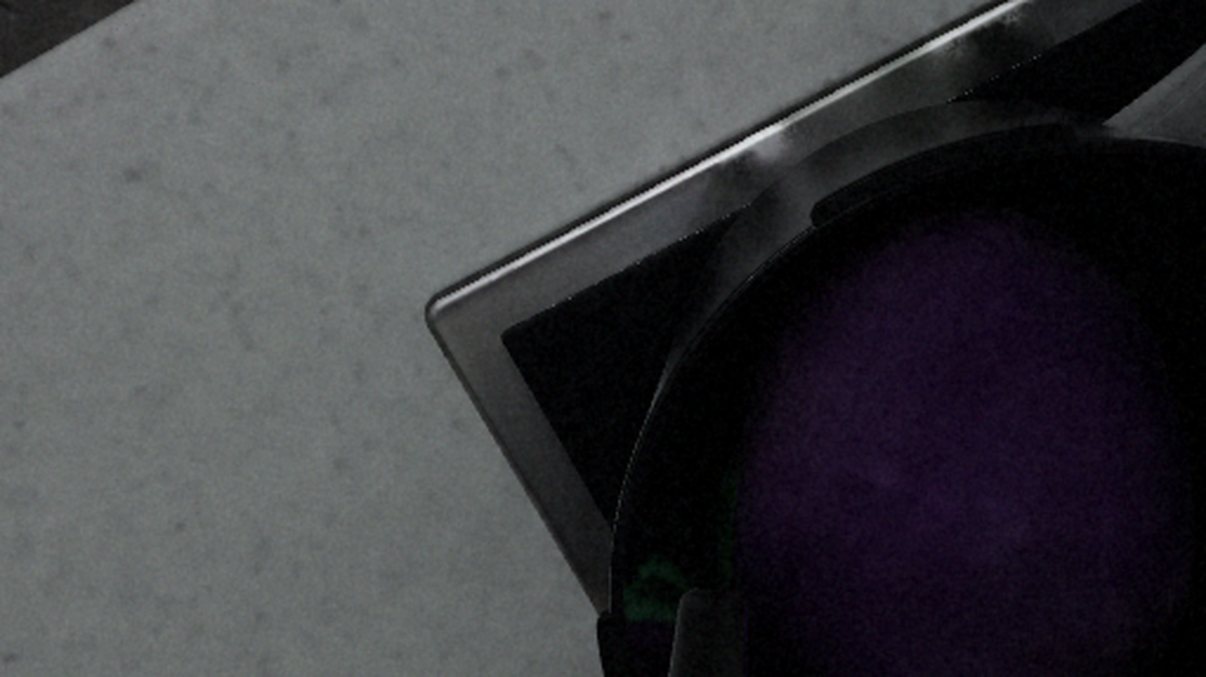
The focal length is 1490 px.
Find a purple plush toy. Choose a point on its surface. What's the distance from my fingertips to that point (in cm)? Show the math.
Where the fingertips would meet: pixel (1053, 633), depth ≈ 17.0 cm
Purple plush toy: pixel (952, 602), depth ≈ 20.7 cm
Forward = object depth - fingertip depth = 20.7 - 17.0 = 3.7 cm
Right of the fingertips ≈ -0.6 cm
Down from the fingertips ≈ 0.3 cm
Straight-line distance = sqrt(forward^2 + right^2 + down^2) = sqrt(3.7^2 + (-0.6)^2 + 0.3^2) = 3.8 cm
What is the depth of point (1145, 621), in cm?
21.3
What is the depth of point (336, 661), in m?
0.283
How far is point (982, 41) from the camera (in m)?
0.247
